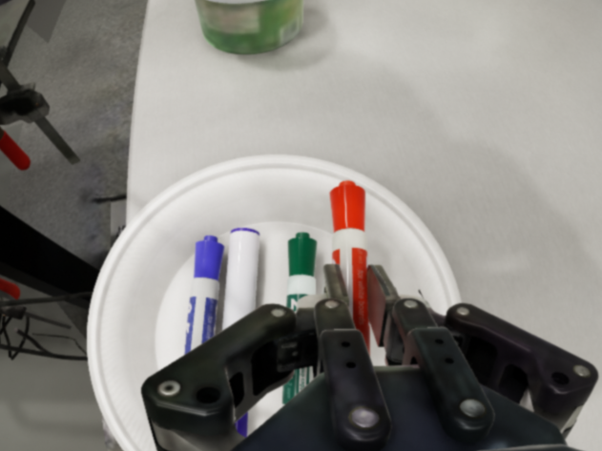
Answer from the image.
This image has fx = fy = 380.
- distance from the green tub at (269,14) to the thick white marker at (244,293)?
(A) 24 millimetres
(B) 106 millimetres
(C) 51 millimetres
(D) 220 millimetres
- D
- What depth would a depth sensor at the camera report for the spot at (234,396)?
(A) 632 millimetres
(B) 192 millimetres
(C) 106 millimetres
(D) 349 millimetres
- C
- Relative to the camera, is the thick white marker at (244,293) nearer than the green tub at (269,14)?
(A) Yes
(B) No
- A
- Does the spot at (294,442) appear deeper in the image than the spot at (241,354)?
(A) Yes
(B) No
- B
